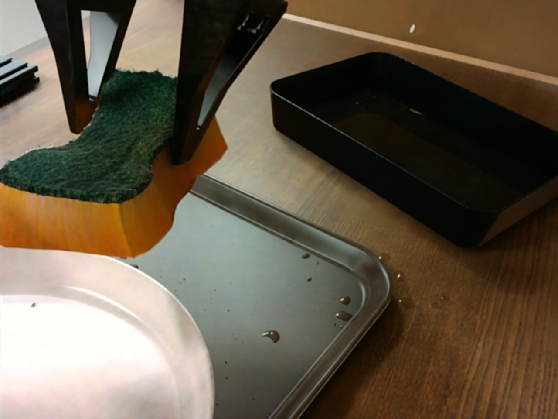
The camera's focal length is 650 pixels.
What is the true 3D distance from the point at (411, 297) to the black tray at (424, 118)? Answer in a sentence.

The segment joining the point at (411, 297) and the black tray at (424, 118) has a length of 281 millimetres.

Which one's further back, the point at (136, 380) or the black tray at (424, 118)? Answer in a sentence.

As for the point at (136, 380) and the black tray at (424, 118), the farther away is the black tray at (424, 118).

I need to know if the point at (175, 417) is closer than 500 millimetres to the camera.

yes

How far does the point at (297, 252) lie from the point of view of this shot? Answer in a sentence.

The point at (297, 252) has a depth from the camera of 500 millimetres.

The point at (411, 297) closer than 290 millimetres to the lens?

no

Would you say the point at (387, 334) or the point at (520, 273) is farther from the camera? Answer in a sentence.

Between the point at (387, 334) and the point at (520, 273), the more distant from the lens is the point at (520, 273).

